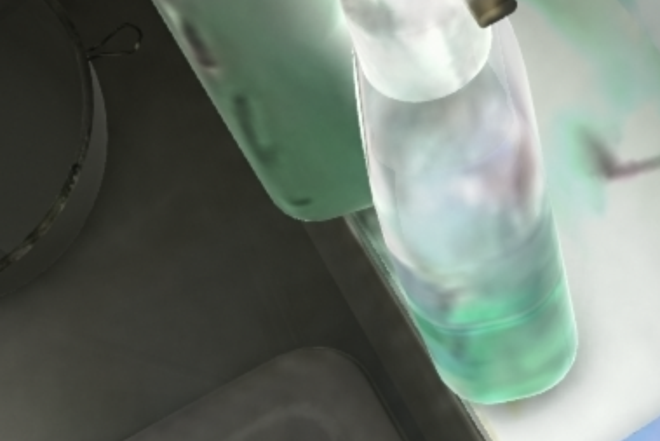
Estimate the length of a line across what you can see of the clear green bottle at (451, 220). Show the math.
Physical size ≈ 3.9 cm
Endpoints: (383, 234), (551, 200)
Size in the image = √((551 - 383)² + (234 - 200)²) = 171 px
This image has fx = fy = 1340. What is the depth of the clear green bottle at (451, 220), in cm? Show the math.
Depth = focal length · physical size / size in the image = 1340 · 3.9 / 171 = 30.6 cm
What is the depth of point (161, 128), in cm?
77.8
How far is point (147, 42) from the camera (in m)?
0.807
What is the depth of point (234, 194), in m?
0.746
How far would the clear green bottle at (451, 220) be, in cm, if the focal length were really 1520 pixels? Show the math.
Depth = focal length · physical size / size in the image = 1520 · 3.9 / 171 = 34.7 cm
